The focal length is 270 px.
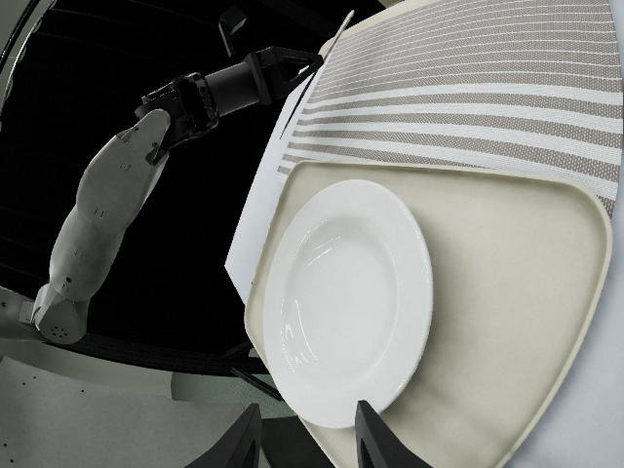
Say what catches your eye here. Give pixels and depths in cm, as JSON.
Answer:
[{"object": "white deep plate", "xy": [348, 316], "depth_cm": 22.2}]

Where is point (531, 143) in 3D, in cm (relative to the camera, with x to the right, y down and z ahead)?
(14.6, -6.0, 13.1)

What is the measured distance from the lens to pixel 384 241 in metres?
0.189

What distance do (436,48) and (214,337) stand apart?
197.5cm

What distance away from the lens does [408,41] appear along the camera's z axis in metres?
0.258

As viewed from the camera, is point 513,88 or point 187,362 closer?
point 513,88

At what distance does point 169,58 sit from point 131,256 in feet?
3.847

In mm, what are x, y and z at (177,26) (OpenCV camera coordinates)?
(-763, -1180, 1084)

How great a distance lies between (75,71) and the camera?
85.7cm

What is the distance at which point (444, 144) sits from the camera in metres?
0.195

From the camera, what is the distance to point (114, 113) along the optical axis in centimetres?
108.1

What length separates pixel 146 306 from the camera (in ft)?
4.857

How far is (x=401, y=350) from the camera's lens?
145 mm

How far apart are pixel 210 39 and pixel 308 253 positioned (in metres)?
1.579

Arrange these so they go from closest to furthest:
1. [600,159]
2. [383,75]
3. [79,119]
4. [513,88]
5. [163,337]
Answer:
[600,159], [513,88], [383,75], [79,119], [163,337]

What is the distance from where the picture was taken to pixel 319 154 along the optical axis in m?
0.360

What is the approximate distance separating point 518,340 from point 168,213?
63.78 inches

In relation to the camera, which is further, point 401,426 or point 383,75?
point 383,75
